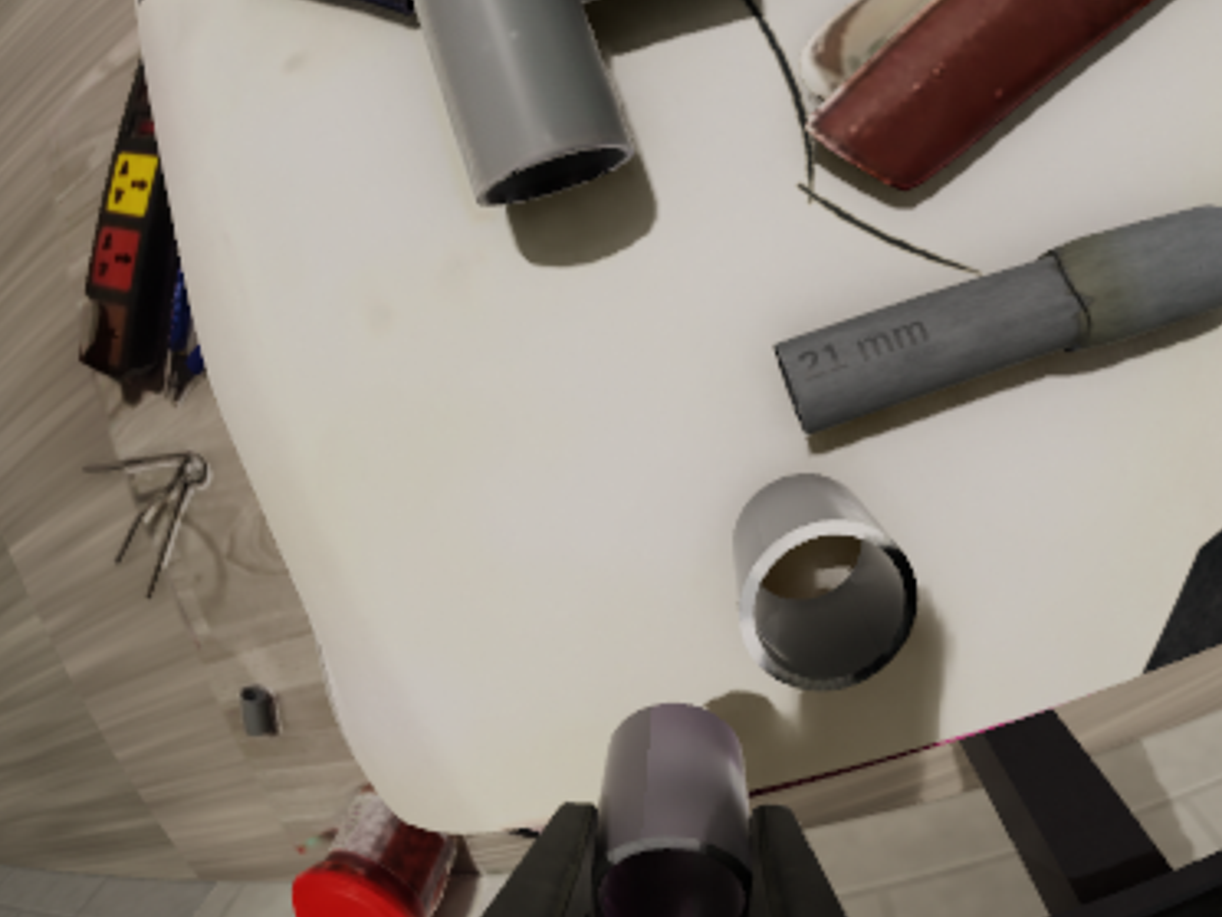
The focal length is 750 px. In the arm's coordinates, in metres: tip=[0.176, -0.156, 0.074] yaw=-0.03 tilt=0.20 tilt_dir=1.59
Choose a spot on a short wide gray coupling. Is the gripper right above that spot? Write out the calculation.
Short wide gray coupling: at (836, 632)
Going straight down, the gripper lands at: (689, 591)
Gap right in the image ≈ 0.033 m
Gap up in the image ≈ 0.002 m
Image right, in the arm's axes = (cos(yaw), sin(yaw)) = (cos(-0.03), sin(-0.03)) = (1.000, -0.030)
Image up, in the arm's axes = (-sin(yaw), cos(yaw)) = (0.030, 1.000)
Move = gap right × image right + gap up × image up = 0.033 × (1.000, -0.030) + 0.002 × (0.030, 1.000) = (0.033, 0.001) m
Goal = tip + move = (0.176, -0.156) + (0.033, 0.001) = (0.209, -0.155) m
Length of the move = √(0.033² + 0.001²) = 0.033 m
Lined up (within 0.02 m)? 0.033 ≥ 0.02, so no
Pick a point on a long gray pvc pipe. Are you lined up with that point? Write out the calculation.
Long gray pvc pipe: at (872, 366)
Going straight down, the gripper lands at: (689, 591)
Gap right in the image ≈ 0.035 m
Gap up in the image ≈ 0.059 m
Image right, in the arm's axes = (cos(yaw), sin(yaw)) = (cos(-0.03), sin(-0.03)) = (1.000, -0.030)
Image up, in the arm's axes = (-sin(yaw), cos(yaw)) = (0.030, 1.000)
Move = gap right × image right + gap up × image up = 0.035 × (1.000, -0.030) + 0.059 × (0.030, 1.000) = (0.037, 0.058) m
Goal = tip + move = (0.176, -0.156) + (0.037, 0.058) = (0.213, -0.098) m
Length of the move = √(0.037² + 0.058²) = 0.069 m
Lined up (within 0.02 m)? 0.069 ≥ 0.02, so no
